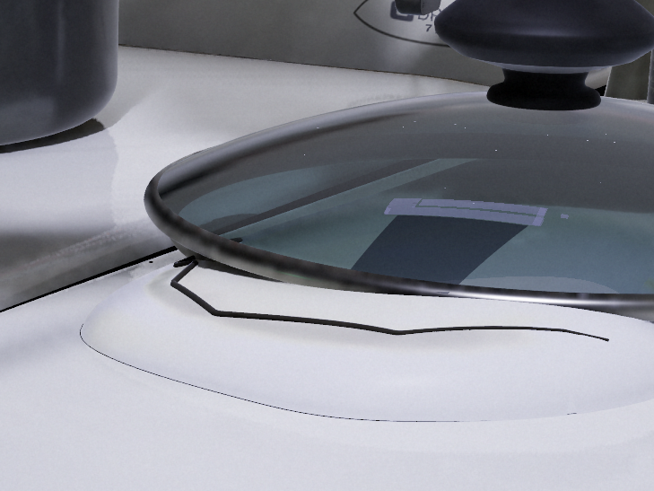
In camera coordinates, the surface at (198, 112) has a depth of 58.0 centimeters.
Given the surface at (641, 93) and the surface at (50, 139), the farther one from the lens is the surface at (641, 93).
The surface at (549, 16) lies at roughly 34.7 centimeters from the camera.
Between the surface at (198, 112) and the surface at (549, 16), the distance is 25.2 centimeters.
From where the picture was taken, the surface at (95, 203) is about 43.8 centimeters away.
